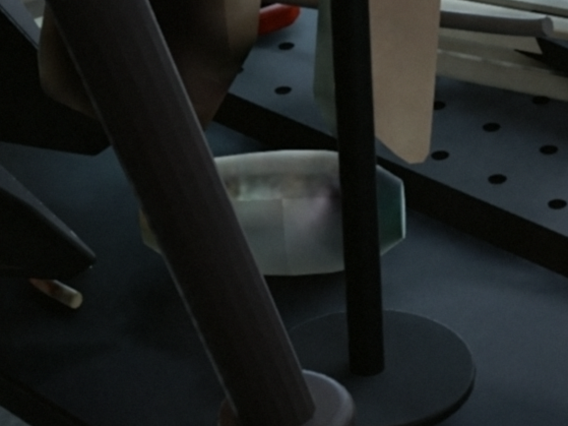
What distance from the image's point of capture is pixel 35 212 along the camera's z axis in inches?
24.25

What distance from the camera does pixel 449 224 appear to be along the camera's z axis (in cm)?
69.1

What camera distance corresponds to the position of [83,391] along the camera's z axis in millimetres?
623

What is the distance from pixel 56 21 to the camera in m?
0.41

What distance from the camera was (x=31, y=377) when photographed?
631 millimetres

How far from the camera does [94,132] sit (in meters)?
0.69

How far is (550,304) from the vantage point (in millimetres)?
648

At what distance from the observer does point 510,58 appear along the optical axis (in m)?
0.75

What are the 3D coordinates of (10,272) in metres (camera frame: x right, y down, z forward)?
(-0.080, 0.017, 0.630)

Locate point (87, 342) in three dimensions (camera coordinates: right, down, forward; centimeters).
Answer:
(-5.9, 3.9, 64.5)

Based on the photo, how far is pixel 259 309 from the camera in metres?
0.46
